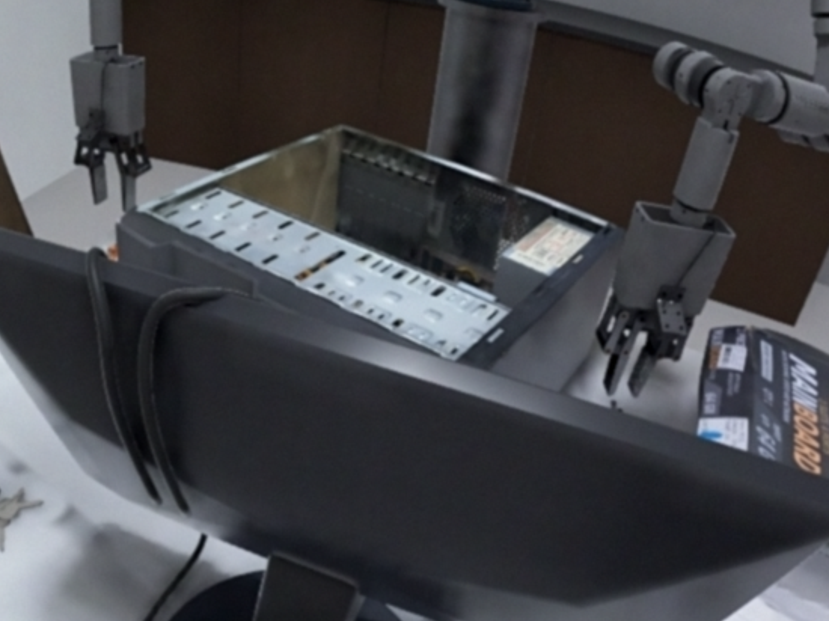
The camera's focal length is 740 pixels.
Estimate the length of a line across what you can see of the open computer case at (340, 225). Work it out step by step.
Real size ≈ 48.5 cm
Endpoints: (194, 182), (604, 303)
Size in pixels = √((604 - 194)² + (303 - 182)²) = 427 px
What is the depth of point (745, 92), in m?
0.56
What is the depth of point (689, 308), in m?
0.68
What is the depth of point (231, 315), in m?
0.30
